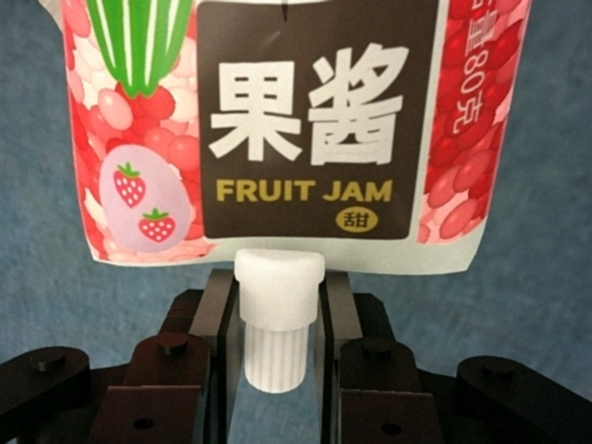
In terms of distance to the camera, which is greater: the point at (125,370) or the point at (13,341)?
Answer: point at (13,341)
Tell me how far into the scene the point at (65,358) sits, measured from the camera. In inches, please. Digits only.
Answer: 4.4
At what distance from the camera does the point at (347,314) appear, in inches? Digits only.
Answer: 5.2
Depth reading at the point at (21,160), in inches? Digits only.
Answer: 13.0
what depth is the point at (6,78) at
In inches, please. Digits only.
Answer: 12.4
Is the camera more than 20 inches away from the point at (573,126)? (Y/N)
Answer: N
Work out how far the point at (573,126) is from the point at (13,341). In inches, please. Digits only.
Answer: 11.7
